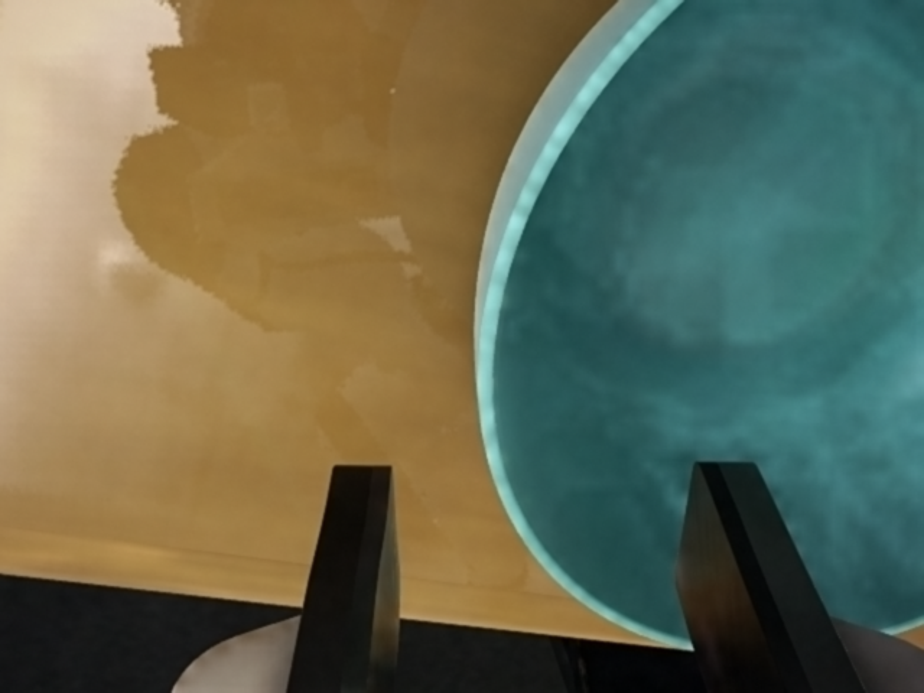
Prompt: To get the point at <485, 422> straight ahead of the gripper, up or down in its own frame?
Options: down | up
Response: down

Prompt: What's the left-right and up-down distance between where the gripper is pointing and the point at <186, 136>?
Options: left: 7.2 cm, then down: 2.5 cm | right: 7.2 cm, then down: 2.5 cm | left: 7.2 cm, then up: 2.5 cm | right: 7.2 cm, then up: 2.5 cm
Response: left: 7.2 cm, then up: 2.5 cm

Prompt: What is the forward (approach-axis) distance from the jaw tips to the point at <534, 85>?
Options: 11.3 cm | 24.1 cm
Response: 11.3 cm

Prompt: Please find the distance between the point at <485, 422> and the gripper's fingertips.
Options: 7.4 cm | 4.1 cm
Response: 4.1 cm

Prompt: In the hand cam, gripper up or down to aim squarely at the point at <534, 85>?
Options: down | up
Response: up

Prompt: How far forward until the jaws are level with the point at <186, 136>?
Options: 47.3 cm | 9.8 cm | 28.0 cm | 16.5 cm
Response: 9.8 cm

